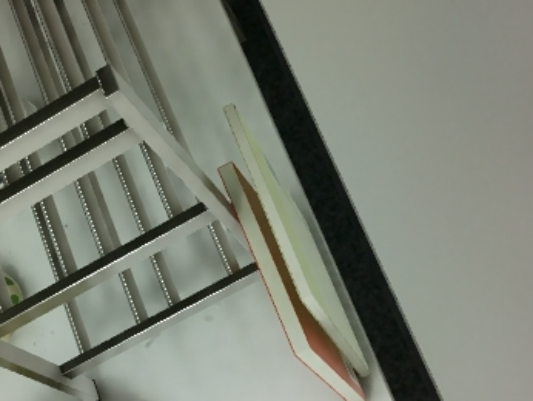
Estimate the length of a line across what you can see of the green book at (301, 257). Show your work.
Physical size ~ 20.2 cm
Endpoints: (241, 116), (344, 356)
Apparent size = sqrt((344 - 241)**2 + (356 - 116)**2) = 261 px
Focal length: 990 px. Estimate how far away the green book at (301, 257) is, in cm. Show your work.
Depth = focal length * physical size / apparent size = 990 * 20.2 / 261 = 76.6 cm
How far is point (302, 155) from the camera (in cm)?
178.8
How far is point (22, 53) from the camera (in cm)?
111.6
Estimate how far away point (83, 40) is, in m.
1.088
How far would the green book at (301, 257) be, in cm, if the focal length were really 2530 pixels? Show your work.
Depth = focal length * physical size / apparent size = 2530 * 20.2 / 261 = 195.8 cm
